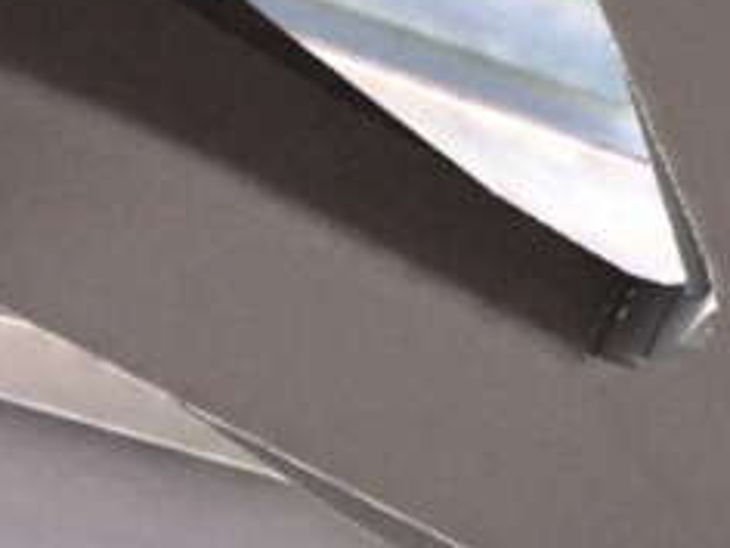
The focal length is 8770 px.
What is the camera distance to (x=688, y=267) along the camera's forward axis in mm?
282

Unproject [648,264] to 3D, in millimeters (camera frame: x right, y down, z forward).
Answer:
(18, -1, 548)

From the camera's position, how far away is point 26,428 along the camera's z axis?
559 mm

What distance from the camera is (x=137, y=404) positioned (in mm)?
557

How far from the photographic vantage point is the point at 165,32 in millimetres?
283

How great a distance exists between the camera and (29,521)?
1.800 ft

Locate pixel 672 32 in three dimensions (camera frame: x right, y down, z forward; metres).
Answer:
(0.010, -0.007, 0.272)

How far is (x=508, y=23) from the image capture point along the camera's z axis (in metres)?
0.604

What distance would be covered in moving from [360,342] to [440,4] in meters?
0.327

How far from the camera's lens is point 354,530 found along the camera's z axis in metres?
0.548

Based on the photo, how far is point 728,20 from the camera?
27.1cm

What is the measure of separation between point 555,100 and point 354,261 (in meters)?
0.321

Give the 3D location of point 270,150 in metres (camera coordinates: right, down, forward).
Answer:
(-0.003, -0.004, 0.280)

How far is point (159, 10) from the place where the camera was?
283 mm
